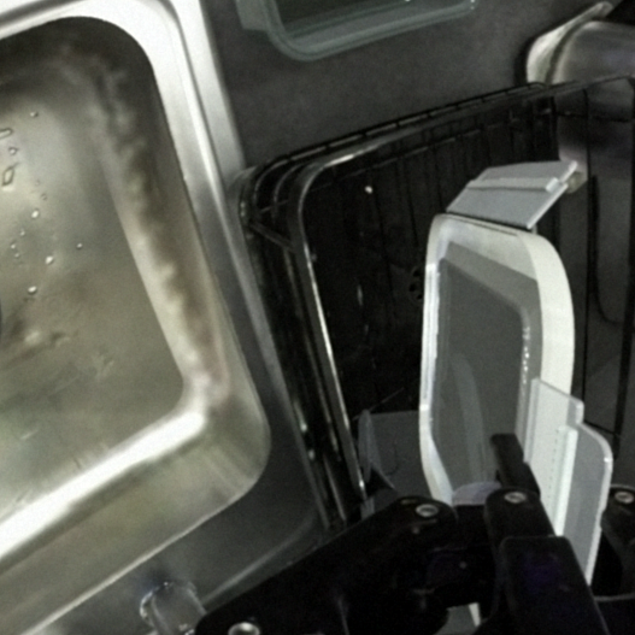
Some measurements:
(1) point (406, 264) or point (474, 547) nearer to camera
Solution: point (474, 547)
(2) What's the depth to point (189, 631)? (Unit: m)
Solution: approx. 0.406 m
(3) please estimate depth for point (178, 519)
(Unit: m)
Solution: approx. 0.464 m
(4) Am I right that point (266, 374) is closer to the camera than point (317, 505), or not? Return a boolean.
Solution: true
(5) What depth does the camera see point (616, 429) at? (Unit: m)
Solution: approx. 0.555 m
